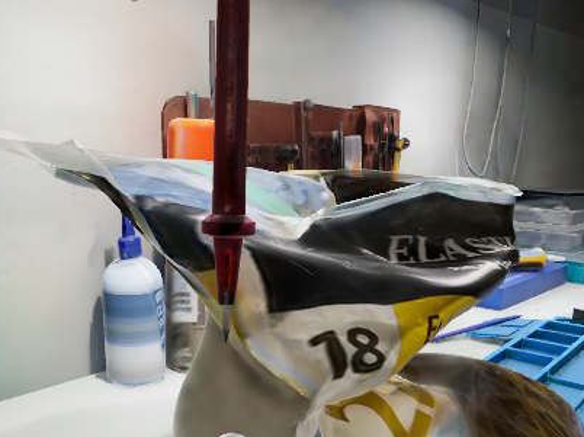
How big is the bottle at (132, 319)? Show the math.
True size ≈ 9.8 cm
Edges: (131, 261), (135, 384)
Apparent size = √((135 - 131)² + (384 - 261)²) = 123 px
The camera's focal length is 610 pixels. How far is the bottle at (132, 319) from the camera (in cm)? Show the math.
Distance = focal length × true size / apparent size = 610 × 9.8 / 123 = 48.6 cm
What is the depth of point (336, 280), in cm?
21.2
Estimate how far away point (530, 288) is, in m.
0.760
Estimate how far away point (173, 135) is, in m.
0.473
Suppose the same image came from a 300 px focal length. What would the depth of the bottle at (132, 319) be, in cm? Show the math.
Distance = focal length × true size / apparent size = 300 × 9.8 / 123 = 23.9 cm
